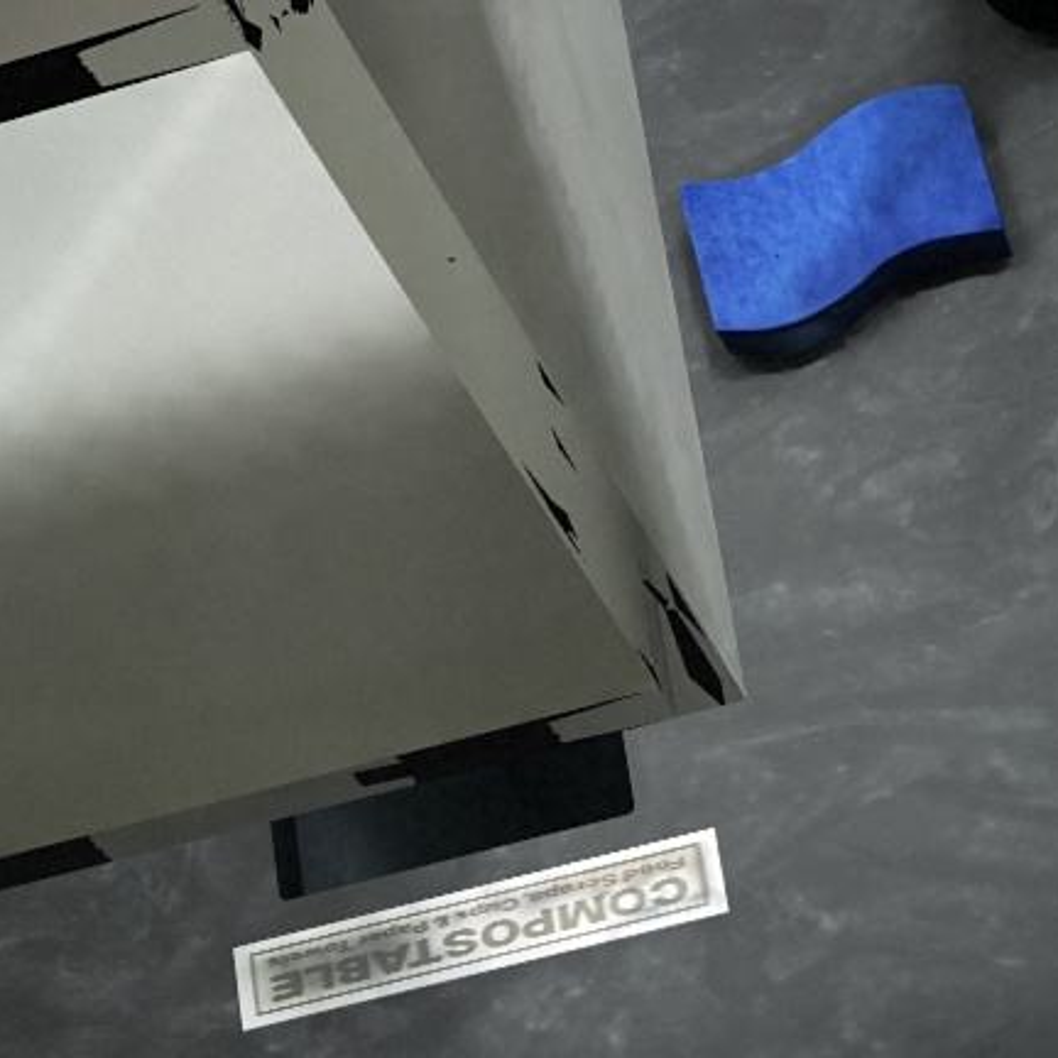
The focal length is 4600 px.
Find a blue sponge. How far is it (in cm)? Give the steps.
Location: (887, 219)
Opposite edges: (703, 285), (984, 158)
Size in pixels = √((984 - 703)² + (285 - 158)²) = 308 px
Physical size ≈ 11.4 cm
Distance from the camera = focal length × physical size / size in pixels = 4600 × 11.4 / 308 = 170.3 cm
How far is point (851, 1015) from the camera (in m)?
1.591
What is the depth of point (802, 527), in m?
1.680
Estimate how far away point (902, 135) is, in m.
1.716
